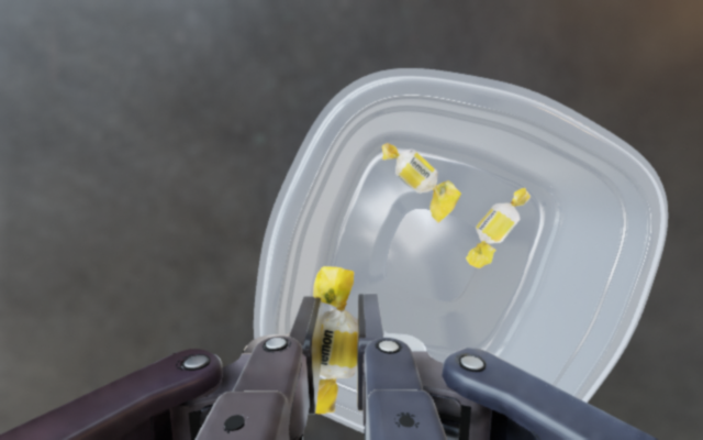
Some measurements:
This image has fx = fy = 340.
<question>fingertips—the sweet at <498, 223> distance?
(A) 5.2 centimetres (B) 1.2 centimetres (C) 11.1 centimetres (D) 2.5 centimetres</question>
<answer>C</answer>
